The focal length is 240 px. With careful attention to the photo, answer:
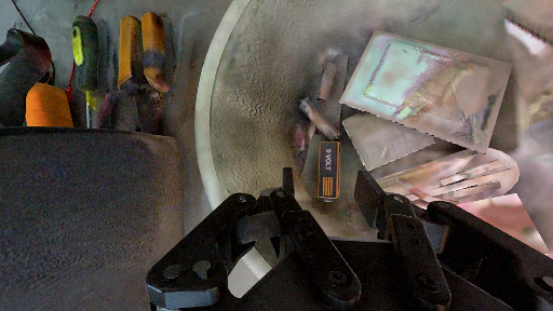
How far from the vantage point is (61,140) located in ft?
0.543

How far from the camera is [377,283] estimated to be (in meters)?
0.074

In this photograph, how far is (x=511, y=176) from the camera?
0.534ft

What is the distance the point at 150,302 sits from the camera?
0.074 meters

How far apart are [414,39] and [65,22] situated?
44.3 centimetres

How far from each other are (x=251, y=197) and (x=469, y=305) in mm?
86

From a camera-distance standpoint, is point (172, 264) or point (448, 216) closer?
point (172, 264)

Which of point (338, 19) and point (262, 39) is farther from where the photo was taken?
point (338, 19)

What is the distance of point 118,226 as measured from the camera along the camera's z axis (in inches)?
7.62

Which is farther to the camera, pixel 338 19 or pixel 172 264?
pixel 338 19

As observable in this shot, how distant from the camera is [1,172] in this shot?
14.1 centimetres

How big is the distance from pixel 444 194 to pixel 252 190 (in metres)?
0.134

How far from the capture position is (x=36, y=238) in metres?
0.153

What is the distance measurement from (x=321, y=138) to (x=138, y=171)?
165mm

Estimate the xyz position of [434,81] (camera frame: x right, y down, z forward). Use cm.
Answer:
(11.8, -5.5, 18.0)

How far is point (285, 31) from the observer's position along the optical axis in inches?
7.12

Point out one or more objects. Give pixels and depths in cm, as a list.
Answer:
- pale green packet (420, 100): 17.6 cm
- orange handled pliers (134, 49): 27.0 cm

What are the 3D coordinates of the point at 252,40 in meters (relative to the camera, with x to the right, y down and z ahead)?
(-0.017, -0.079, 0.165)
